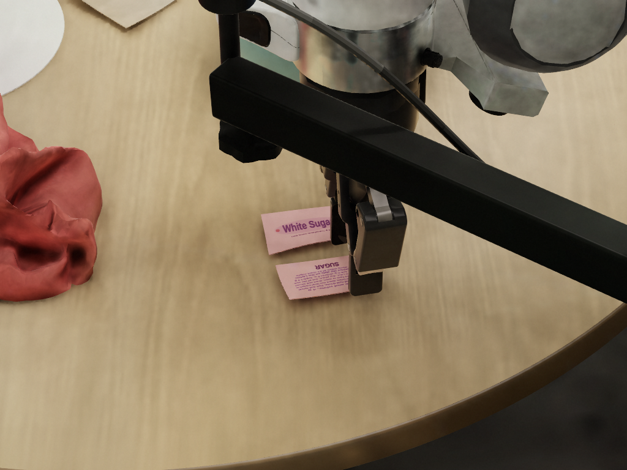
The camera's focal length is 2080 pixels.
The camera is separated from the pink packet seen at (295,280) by 1.38 m.
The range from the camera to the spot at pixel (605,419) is 2.26 m.
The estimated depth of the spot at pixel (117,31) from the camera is 1.59 m.
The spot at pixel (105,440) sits 1.28 m from the camera.
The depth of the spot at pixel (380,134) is 0.88 m.
